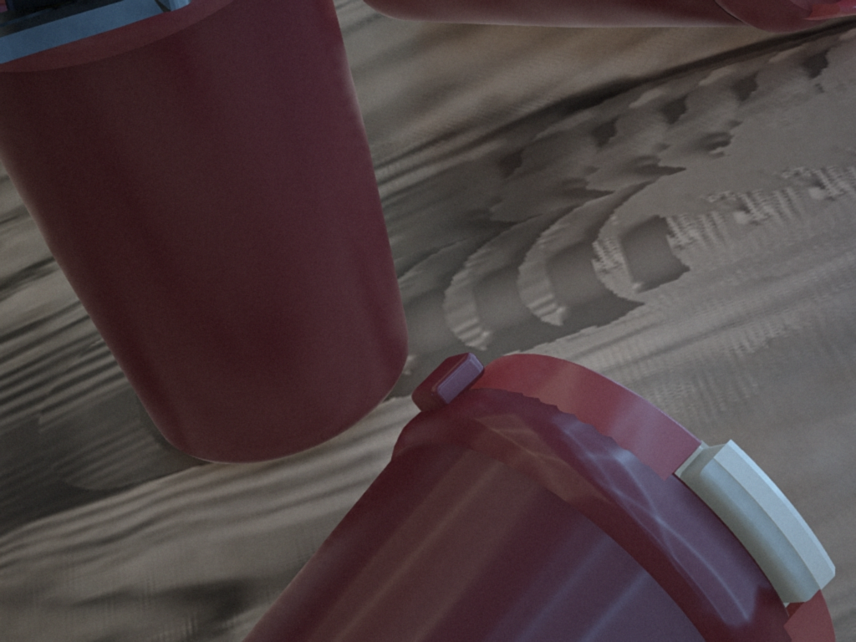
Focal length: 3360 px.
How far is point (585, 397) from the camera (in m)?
0.570
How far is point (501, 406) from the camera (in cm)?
57.2
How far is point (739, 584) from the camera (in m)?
0.558
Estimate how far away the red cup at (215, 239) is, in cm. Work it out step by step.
Real size ≈ 7.0 cm
Opposite edges: (66, 277), (380, 197)
Size in pixels = √((380 - 66)² + (277 - 197)²) = 324 px
Depth = focal length · real size / size in pixels = 3360 · 7.0 / 324 = 72.6 cm
